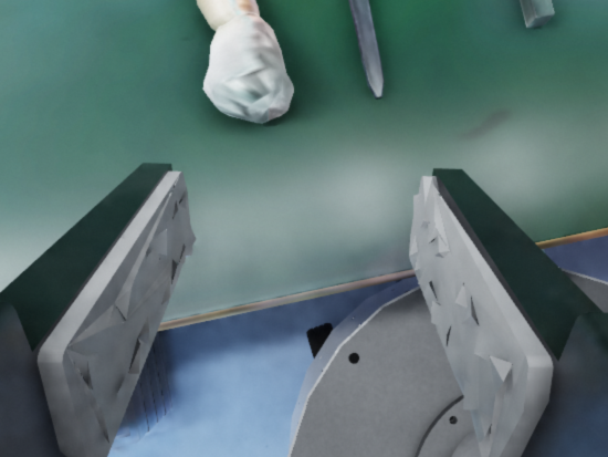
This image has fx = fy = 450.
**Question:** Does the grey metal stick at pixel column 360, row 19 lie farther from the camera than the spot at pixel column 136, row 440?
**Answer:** No

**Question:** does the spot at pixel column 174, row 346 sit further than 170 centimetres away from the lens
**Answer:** No

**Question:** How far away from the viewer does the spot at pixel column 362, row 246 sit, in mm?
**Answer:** About 115 millimetres

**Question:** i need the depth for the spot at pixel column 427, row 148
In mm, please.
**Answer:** About 118 millimetres

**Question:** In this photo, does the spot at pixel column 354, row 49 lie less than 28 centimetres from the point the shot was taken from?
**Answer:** Yes

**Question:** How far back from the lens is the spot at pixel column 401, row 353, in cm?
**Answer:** About 51.4 centimetres

